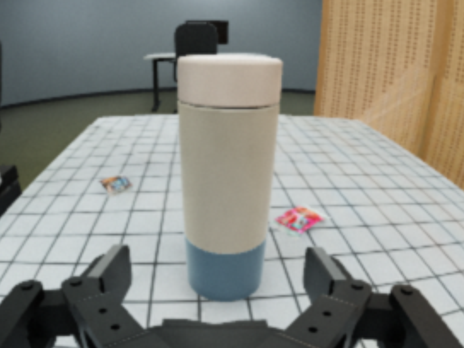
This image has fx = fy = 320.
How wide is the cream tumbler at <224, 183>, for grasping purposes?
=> 5.8 cm
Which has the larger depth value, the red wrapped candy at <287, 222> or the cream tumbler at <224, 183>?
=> The red wrapped candy
